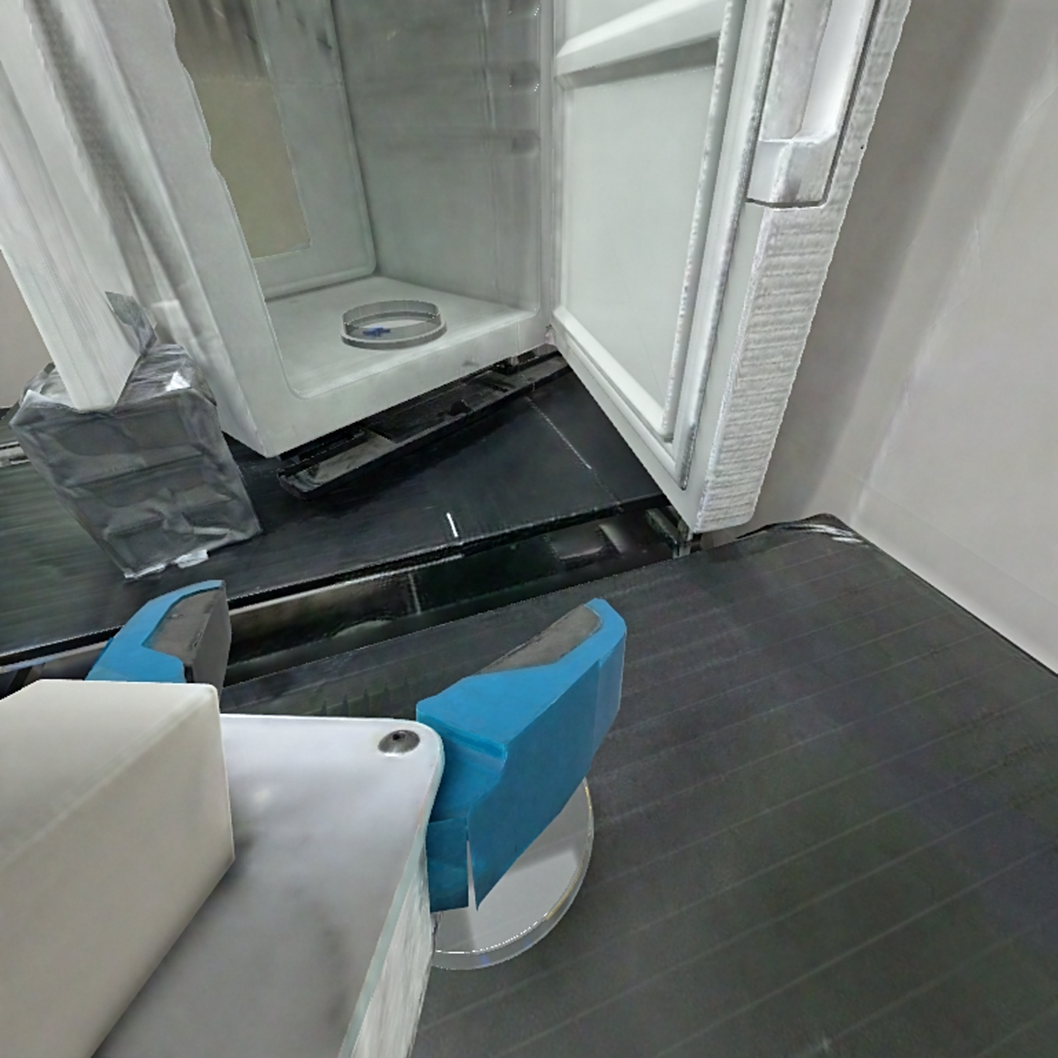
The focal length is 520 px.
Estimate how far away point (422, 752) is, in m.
0.094
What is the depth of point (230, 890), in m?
0.069
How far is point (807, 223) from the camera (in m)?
0.204
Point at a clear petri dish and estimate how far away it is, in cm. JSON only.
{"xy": [400, 317], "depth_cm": 50.8}
